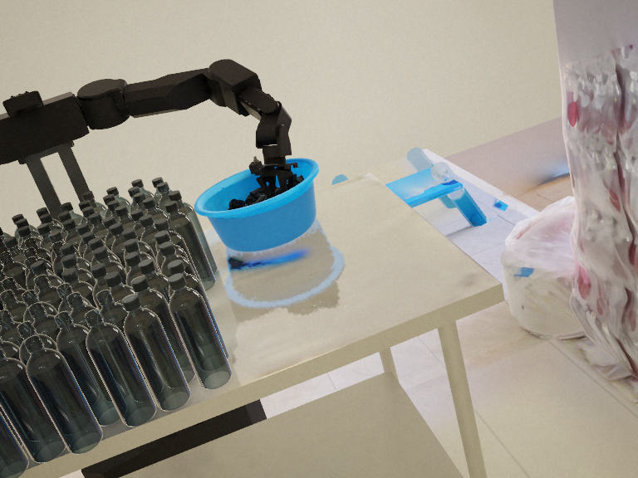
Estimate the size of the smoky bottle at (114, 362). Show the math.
Real span ≈ 22.2 cm
Edges: (89, 311), (145, 423)
Apparent span = sqrt((145 - 89)^2 + (423 - 311)^2) = 125 px
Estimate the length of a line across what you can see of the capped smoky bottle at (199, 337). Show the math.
Real span ≈ 6.2 cm
Edges: (182, 344), (216, 331)
Apparent span = sqrt((216 - 182)^2 + (344 - 331)^2) = 36 px
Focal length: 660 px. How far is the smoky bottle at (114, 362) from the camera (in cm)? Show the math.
Depth = focal length * real span / apparent span = 660 * 22.2 / 125 = 117.2 cm
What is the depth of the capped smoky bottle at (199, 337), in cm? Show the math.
Depth = focal length * real span / apparent span = 660 * 6.2 / 36 = 113.7 cm
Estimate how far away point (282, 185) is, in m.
1.675
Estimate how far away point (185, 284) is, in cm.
112.4
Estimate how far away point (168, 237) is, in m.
1.319
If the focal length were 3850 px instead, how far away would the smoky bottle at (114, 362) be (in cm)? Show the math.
Depth = focal length * real span / apparent span = 3850 * 22.2 / 125 = 683.8 cm
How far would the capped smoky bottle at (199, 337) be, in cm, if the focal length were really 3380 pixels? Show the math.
Depth = focal length * real span / apparent span = 3380 * 6.2 / 36 = 582.1 cm
